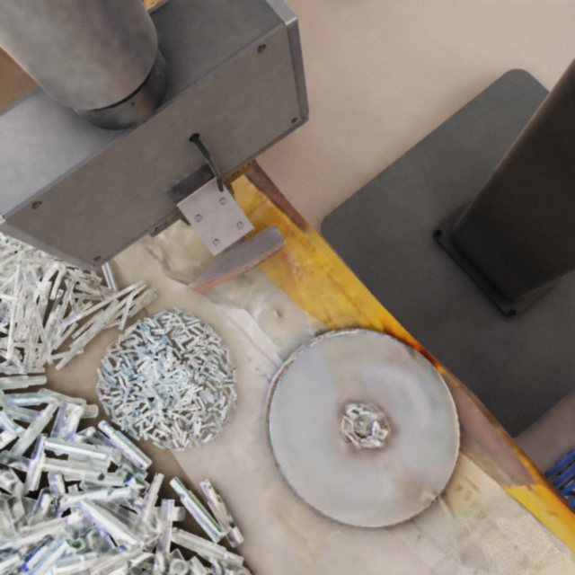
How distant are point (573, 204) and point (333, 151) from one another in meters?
0.53

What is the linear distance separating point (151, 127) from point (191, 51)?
35 millimetres

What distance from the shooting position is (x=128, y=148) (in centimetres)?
21.4

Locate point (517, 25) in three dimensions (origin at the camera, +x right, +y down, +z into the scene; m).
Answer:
(0.450, -0.511, 0.996)

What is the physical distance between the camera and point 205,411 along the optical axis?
14.33 inches

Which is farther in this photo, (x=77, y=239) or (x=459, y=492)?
(x=459, y=492)

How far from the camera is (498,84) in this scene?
93.3 centimetres

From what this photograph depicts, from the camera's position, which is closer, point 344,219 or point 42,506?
point 42,506

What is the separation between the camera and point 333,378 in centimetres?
34.9

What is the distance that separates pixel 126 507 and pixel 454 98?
0.92 m

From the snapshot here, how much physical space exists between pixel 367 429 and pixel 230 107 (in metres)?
0.22

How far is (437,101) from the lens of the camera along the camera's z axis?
982 millimetres

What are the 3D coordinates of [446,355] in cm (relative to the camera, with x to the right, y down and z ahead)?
(26.6, 11.3, 85.0)

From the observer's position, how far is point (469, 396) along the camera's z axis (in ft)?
1.15

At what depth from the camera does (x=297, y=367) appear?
35.3 cm

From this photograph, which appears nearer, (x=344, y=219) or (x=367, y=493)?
(x=367, y=493)

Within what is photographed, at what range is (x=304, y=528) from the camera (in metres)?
0.34
